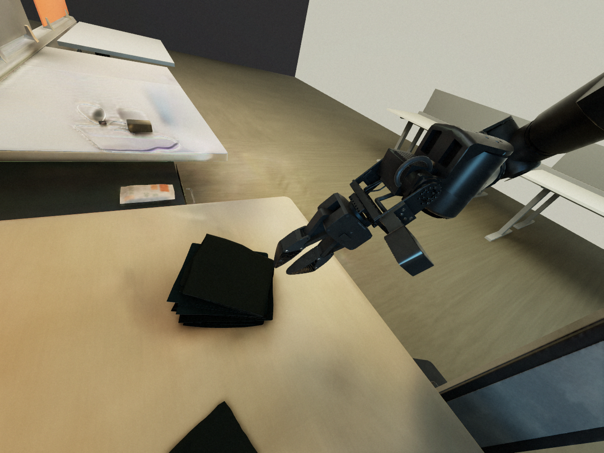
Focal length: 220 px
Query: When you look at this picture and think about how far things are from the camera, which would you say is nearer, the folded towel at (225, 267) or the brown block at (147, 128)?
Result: the folded towel
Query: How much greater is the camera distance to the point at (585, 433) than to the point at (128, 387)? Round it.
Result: 0.08 m
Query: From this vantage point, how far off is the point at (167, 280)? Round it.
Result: 0.48 m
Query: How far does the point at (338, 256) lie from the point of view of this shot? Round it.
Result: 1.73 m
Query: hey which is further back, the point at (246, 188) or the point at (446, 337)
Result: the point at (246, 188)
